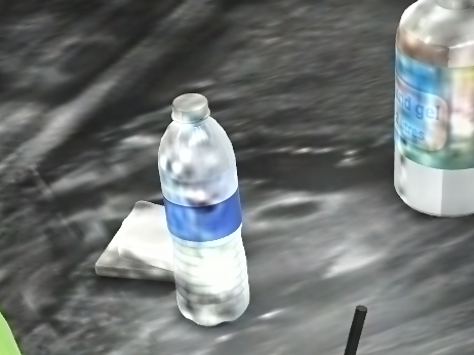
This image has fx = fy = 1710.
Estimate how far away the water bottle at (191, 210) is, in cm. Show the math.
Real size ≈ 6.2 cm
Opposite edges: (165, 214), (239, 204)
Apparent size = √((239 - 165)² + (214 - 204)²) = 75 px
Distance = focal length · real size / apparent size = 1710 · 6.2 / 75 = 141.4 cm
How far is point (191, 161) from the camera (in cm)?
136.2
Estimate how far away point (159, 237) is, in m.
1.527
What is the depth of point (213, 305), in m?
1.438
